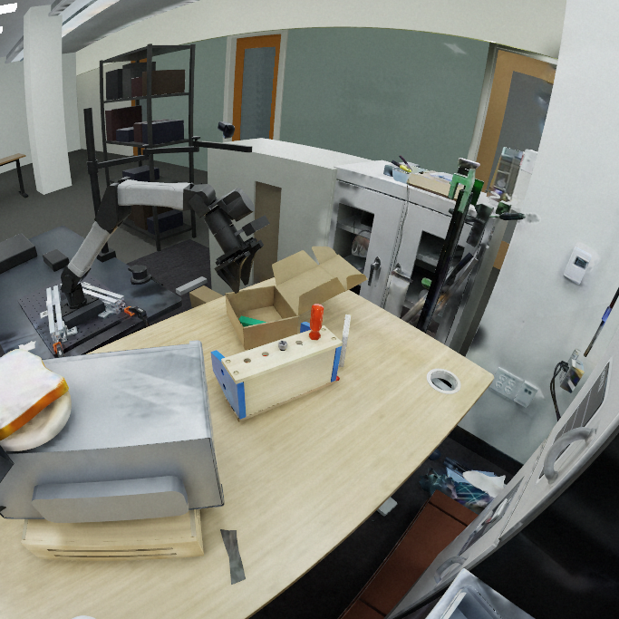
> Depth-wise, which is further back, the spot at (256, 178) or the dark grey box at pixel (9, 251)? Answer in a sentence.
The spot at (256, 178) is farther.
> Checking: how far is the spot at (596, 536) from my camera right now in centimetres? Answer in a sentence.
That's 26.9 cm.
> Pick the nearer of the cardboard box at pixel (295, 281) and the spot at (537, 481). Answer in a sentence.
The spot at (537, 481) is closest.
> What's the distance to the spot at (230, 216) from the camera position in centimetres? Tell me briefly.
Roughly 86.0 cm.
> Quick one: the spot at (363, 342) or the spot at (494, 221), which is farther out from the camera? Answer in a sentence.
The spot at (494, 221) is further.
